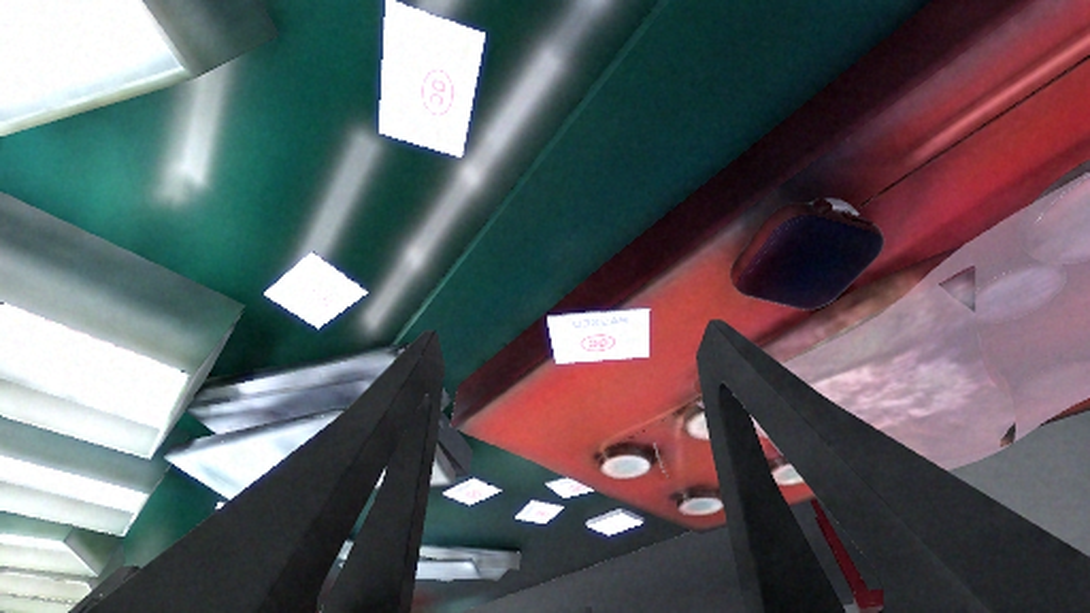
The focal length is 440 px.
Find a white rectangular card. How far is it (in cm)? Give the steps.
Position in the image: (441, 96)
Endpoints: (412, 142), (436, 15)
Apparent size = sqrt((436 - 412)^2 + (142 - 15)^2) = 129 px
Actual size: about 4.6 cm
Distance from the camera = focal length * actual size / apparent size = 440 * 4.6 / 129 = 15.7 cm
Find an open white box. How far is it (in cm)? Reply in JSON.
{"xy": [130, 313], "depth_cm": 20.4}
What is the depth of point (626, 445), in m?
0.279
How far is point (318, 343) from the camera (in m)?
0.264
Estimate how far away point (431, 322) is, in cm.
24.9
